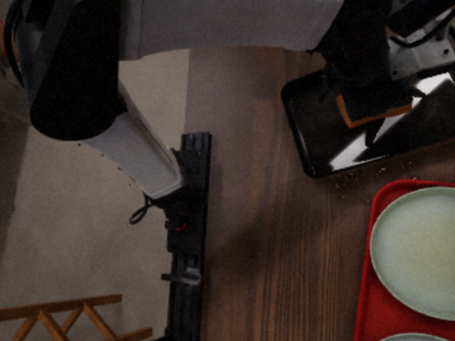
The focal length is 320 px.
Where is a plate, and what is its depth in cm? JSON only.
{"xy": [450, 232], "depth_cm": 46.6}
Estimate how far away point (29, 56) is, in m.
0.23
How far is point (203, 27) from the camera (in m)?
0.23
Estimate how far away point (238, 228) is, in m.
0.59
